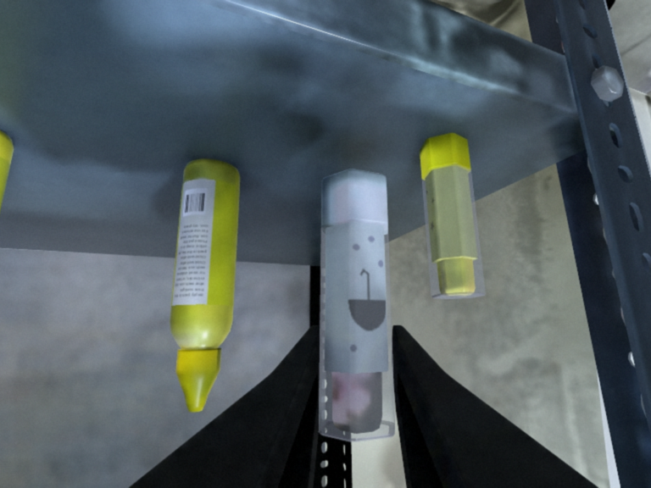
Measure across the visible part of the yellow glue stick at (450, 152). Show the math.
Physical size ≈ 2.3 cm
Edges: (420, 158), (468, 149)
Size in the image = √((468 - 420)² + (158 - 149)²) = 49 px
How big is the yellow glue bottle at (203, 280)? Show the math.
Physical size ≈ 9.4 cm
Edges: (199, 349), (212, 159)
Size in the image = √((212 - 199)² + (349 - 159)²) = 190 px
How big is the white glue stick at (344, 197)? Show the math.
Physical size ≈ 2.1 cm
Edges: (321, 198), (387, 197)
Size in the image = √((387 - 321)² + (198 - 197)²) = 66 px
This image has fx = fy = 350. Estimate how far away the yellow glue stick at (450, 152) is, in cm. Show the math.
Distance = focal length · physical size / size in the image = 350 · 2.3 / 49 = 16.4 cm
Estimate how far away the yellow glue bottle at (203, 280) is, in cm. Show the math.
Distance = focal length · physical size / size in the image = 350 · 9.4 / 190 = 17.3 cm
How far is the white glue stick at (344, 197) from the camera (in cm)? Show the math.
Distance = focal length · physical size / size in the image = 350 · 2.1 / 66 = 11.1 cm
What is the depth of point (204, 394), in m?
0.16
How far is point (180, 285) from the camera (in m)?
0.17
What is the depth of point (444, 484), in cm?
5.7
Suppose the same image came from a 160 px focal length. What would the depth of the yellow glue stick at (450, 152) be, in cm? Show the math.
Distance = focal length · physical size / size in the image = 160 · 2.3 / 49 = 7.5 cm
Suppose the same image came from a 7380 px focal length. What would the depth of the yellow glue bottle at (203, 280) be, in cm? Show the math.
Distance = focal length · physical size / size in the image = 7380 · 9.4 / 190 = 365.1 cm
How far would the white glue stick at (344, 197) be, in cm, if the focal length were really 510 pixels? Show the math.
Distance = focal length · physical size / size in the image = 510 · 2.1 / 66 = 16.2 cm
